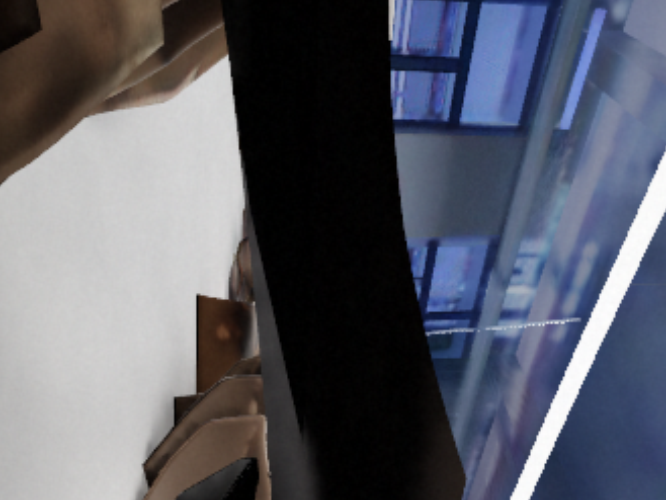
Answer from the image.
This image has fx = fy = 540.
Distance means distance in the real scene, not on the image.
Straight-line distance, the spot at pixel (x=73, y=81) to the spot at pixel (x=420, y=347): 0.313 m.
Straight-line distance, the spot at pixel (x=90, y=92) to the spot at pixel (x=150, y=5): 0.063 m.
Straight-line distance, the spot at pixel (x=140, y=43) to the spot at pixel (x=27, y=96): 0.090 m.
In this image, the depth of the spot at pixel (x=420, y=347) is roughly 0.018 m.
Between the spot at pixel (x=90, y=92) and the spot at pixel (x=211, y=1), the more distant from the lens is the spot at pixel (x=211, y=1).
